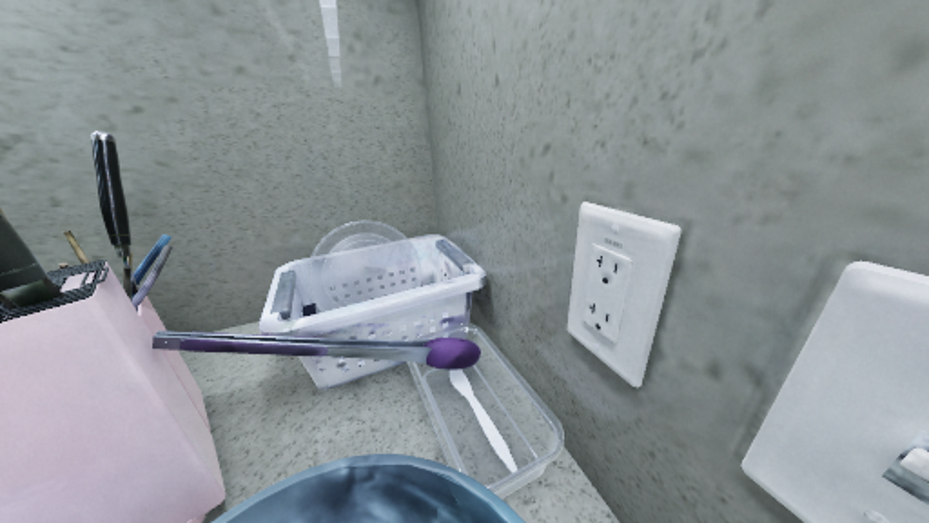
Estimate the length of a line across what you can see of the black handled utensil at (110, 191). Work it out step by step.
True span ≈ 12.6 cm
Opposite edges: (100, 132), (122, 257)
Span in the image = √((122 − 100)² + (257 − 132)²) = 127 px
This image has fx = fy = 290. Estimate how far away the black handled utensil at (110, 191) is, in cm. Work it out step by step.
Depth = focal length × true span / span in the image = 290 × 12.6 / 127 = 28.8 cm
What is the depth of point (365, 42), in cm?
46.6
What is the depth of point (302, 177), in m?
0.501
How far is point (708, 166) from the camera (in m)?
0.137
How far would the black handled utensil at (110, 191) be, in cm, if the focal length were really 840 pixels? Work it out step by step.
Depth = focal length × true span / span in the image = 840 × 12.6 / 127 = 83.3 cm
